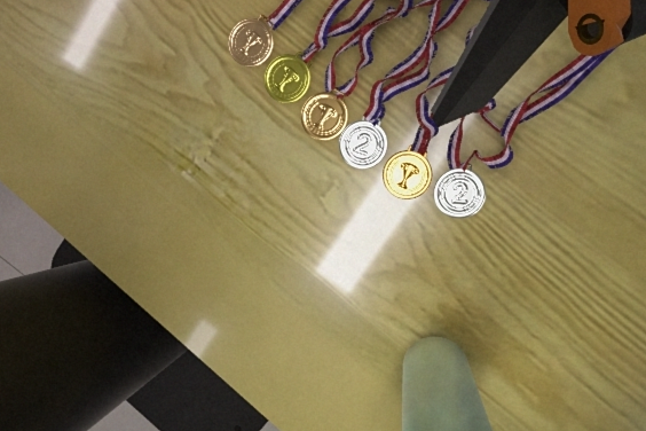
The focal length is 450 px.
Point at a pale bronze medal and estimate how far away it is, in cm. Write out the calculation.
Position in the image: (257, 38)
Endpoints: (250, 18), (250, 66)
Size in pixels = 66 − 18 = 48 px
Real size ≈ 3.7 cm
Depth = focal length × real size ÷ size in pixels = 450 × 3.7 ÷ 48 = 34.7 cm
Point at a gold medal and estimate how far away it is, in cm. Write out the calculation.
Position in the image: (406, 169)
Endpoints: (382, 179), (430, 166)
Size in pixels = √((430 − 382)² + (179 − 166)²) = 50 px
Real size ≈ 3.7 cm
Depth = focal length × real size ÷ size in pixels = 450 × 3.7 ÷ 50 = 33.3 cm
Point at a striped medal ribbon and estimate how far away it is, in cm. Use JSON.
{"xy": [401, 68], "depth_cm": 33.9}
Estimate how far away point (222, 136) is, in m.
0.371
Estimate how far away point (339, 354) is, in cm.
36.5
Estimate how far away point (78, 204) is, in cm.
39.8
